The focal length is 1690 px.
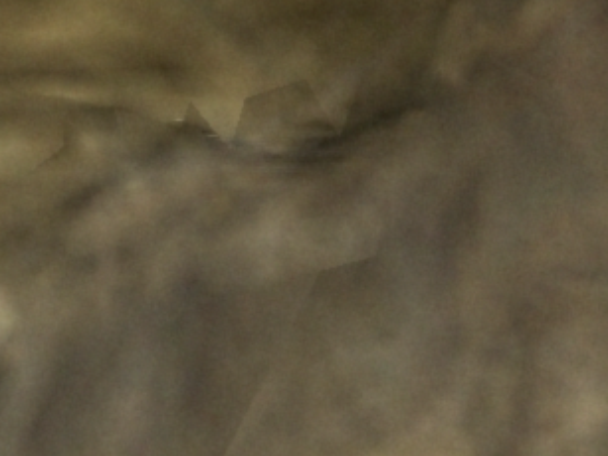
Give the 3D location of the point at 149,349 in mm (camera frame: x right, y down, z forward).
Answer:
(-6, 5, 63)

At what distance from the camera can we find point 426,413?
5.3 cm

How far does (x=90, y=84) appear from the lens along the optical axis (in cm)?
6.1

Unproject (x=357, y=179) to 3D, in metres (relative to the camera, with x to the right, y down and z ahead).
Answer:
(0.002, -0.002, 0.061)

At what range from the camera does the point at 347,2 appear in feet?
0.19

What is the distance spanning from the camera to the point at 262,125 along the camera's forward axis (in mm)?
62

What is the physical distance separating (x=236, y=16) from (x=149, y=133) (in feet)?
0.04

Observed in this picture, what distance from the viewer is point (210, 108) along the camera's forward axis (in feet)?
0.20

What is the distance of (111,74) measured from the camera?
60mm

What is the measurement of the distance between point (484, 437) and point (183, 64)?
0.02 m

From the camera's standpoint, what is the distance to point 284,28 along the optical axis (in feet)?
0.19

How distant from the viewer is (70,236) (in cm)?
7.2

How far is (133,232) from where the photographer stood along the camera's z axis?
0.223ft

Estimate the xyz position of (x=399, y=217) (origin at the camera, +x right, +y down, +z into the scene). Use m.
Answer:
(0.003, 0.000, 0.058)
